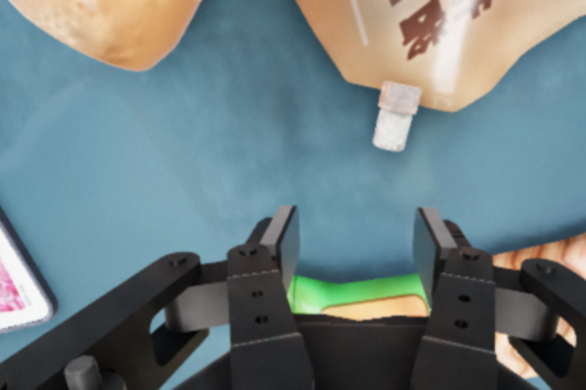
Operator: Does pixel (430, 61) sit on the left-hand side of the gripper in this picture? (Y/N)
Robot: N
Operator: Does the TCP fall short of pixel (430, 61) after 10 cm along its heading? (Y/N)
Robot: N
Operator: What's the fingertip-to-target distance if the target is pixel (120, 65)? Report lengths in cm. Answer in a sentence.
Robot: From the end effector fingertips to pixel (120, 65) it is 12.0 cm.
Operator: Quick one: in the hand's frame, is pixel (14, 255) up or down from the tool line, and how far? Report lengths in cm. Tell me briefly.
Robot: It's 5.2 cm down in the gripper's frame.
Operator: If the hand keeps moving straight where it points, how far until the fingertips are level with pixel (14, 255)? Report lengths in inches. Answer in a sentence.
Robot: Along the gripper's pointing direction, pixel (14, 255) lies ahead of the fingertips by 2.8 in.
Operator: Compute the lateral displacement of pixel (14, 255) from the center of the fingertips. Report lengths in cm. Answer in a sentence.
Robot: The left-right offset of pixel (14, 255) with respect to the end effector is 21.2 cm left.
